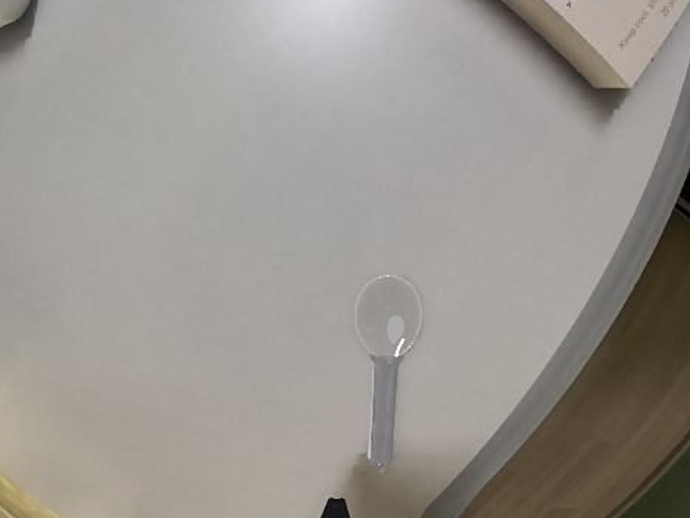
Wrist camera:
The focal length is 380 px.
Projected onto the approach axis, the distance from the fingertips to the clear plastic spoon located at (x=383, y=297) comes to 4.3 cm.
Centering the claw on point (x=172, y=373) means moving it 9.4 cm left and 2.7 cm up.
The lateral shift required before the jaws line up with the clear plastic spoon is 1.8 cm right.
Horizontally, point (x=430, y=233) is offset from the gripper to the right.
In the gripper's frame, the clear plastic spoon sits relative to its pointing line, up or down, at 7.6 cm up.
